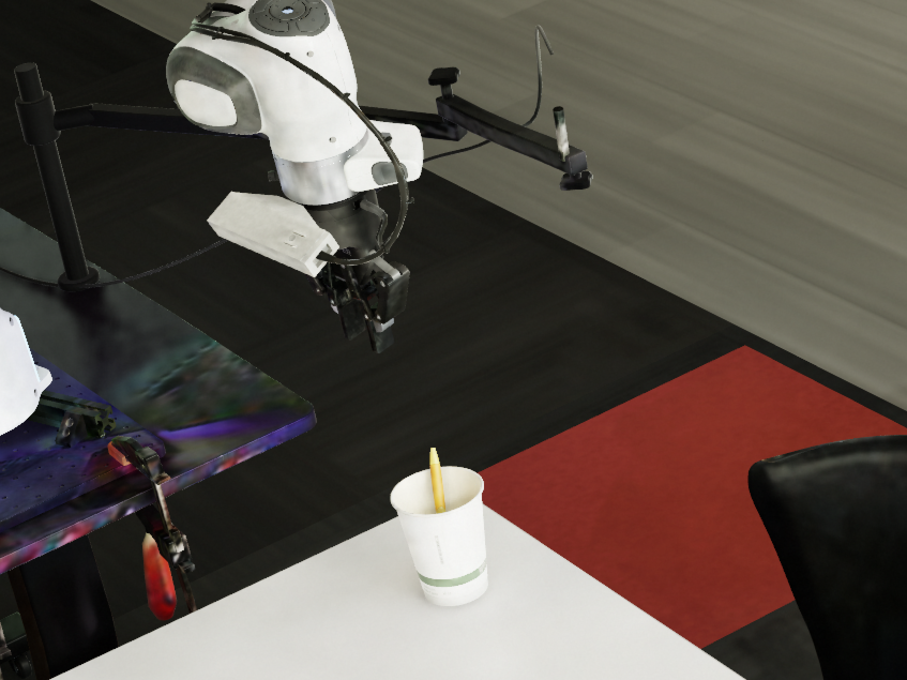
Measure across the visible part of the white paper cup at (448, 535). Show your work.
Actual size ~ 7.3 cm
Endpoints: (405, 538), (483, 534)
Apparent size = sqrt((483 - 405)**2 + (538 - 534)**2) = 78 px
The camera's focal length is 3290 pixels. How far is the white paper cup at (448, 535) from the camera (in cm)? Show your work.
Depth = focal length * actual size / apparent size = 3290 * 7.3 / 78 = 307.9 cm
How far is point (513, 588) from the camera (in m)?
3.104
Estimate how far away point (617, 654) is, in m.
2.973
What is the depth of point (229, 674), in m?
3.059
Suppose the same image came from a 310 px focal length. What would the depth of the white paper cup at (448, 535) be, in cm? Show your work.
Depth = focal length * actual size / apparent size = 310 * 7.3 / 78 = 29.0 cm
